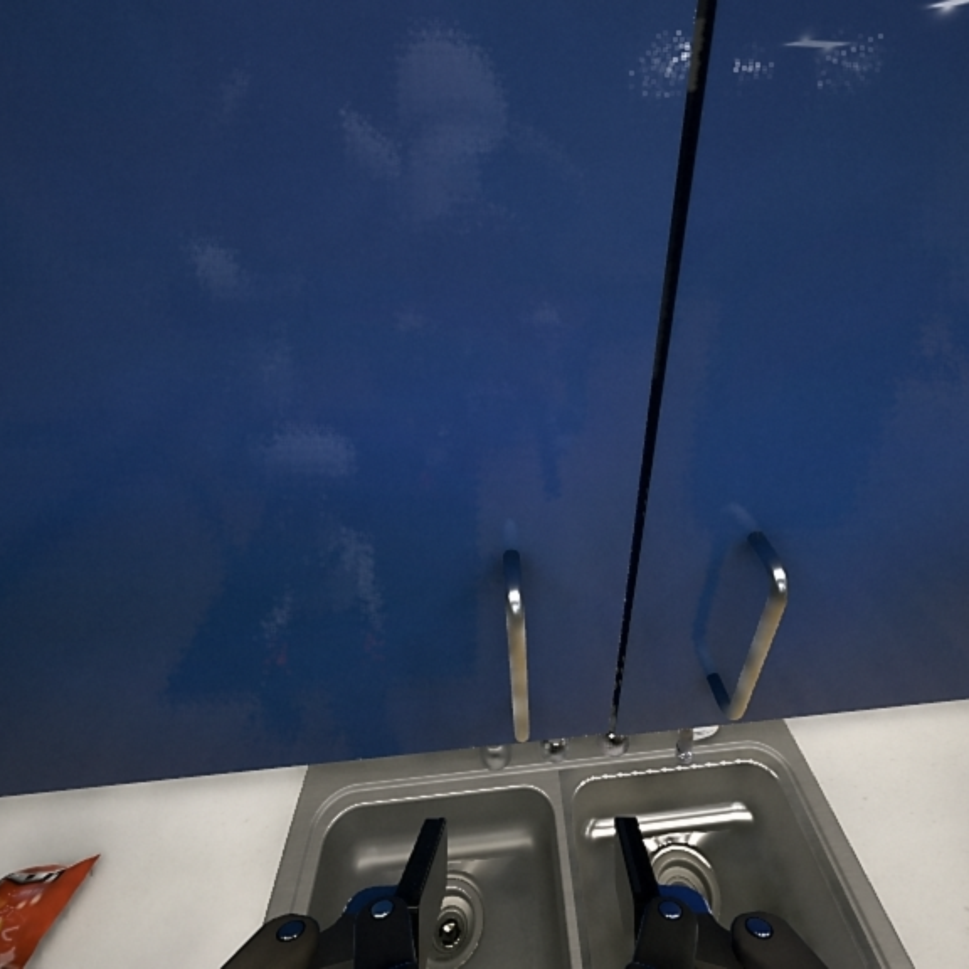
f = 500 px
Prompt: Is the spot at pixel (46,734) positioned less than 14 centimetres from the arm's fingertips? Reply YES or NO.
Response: NO

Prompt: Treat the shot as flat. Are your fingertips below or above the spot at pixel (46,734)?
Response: below

